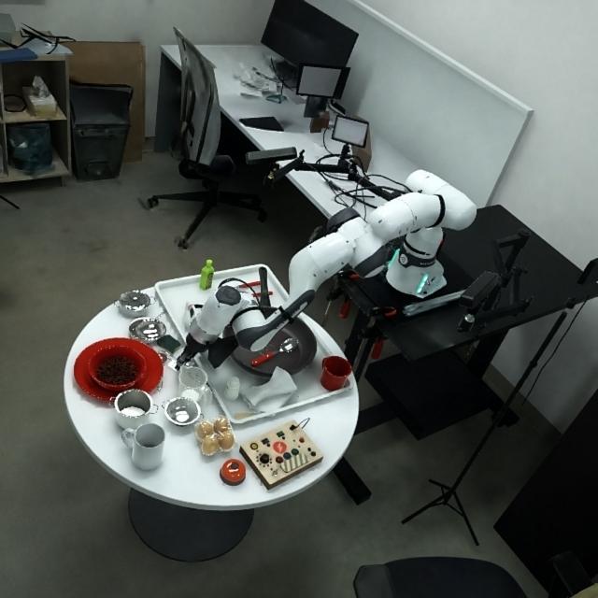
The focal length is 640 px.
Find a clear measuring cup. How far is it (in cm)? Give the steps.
Position in the image: (188, 380)
Endpoints: (179, 387), (208, 387)
Size in pixels = 208 - 179 = 29 px
Real size ≈ 8.3 cm
Distance from the camera = focal length * real size / size in pixels = 640 * 8.3 / 29 = 183.2 cm
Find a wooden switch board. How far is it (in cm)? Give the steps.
Position in the image: (288, 457)
Endpoints: (251, 469), (309, 438)
Size in pixels = sqrt((309 - 251)^2 + (469 - 438)^2) = 66 px
Real size ≈ 19.6 cm
Distance from the camera = focal length * real size / size in pixels = 640 * 19.6 / 66 = 190.1 cm
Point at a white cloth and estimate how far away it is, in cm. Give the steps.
Position in the image: (281, 383)
Endpoints: (249, 408), (291, 377)
Size in pixels = sqrt((291 - 249)^2 + (408 - 377)^2) = 52 px
Real size ≈ 15.7 cm
Distance from the camera = focal length * real size / size in pixels = 640 * 15.7 / 52 = 193.2 cm
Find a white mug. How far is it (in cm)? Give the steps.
Position in the image: (153, 439)
Endpoints: (139, 427), (158, 464)
Size in pixels = sqrt((158 - 139)^2 + (464 - 427)^2) = 42 px
Real size ≈ 11.7 cm
Distance from the camera = focal length * real size / size in pixels = 640 * 11.7 / 42 = 178.3 cm
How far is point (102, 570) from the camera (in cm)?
220.4
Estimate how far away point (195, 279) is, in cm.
230.8
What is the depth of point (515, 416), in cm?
304.1
